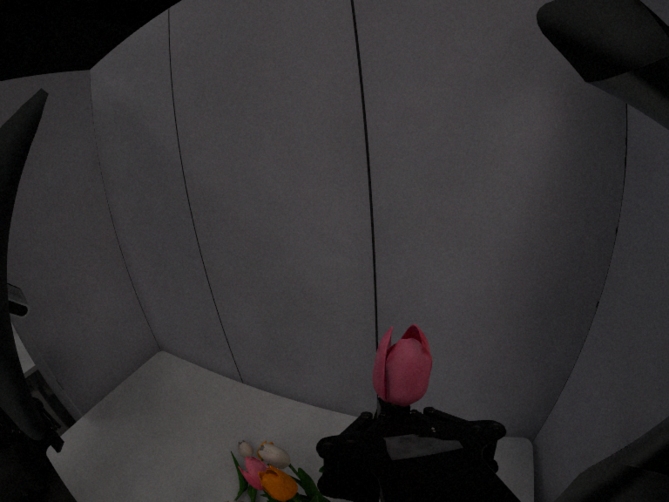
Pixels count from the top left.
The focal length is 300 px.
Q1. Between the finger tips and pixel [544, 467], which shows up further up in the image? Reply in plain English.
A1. In the image, the finger tips appear further up.

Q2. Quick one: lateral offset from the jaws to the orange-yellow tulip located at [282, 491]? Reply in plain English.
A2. Just about 9.1 centimetres to the left.

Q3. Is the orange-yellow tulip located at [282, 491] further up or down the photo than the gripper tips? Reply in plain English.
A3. The orange-yellow tulip located at [282, 491] is further down in the photo.

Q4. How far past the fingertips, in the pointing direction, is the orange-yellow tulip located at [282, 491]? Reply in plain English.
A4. Approximately 8.7 centimetres.

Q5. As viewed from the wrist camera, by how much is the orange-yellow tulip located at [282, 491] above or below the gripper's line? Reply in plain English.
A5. Roughly 15.0 centimetres down.

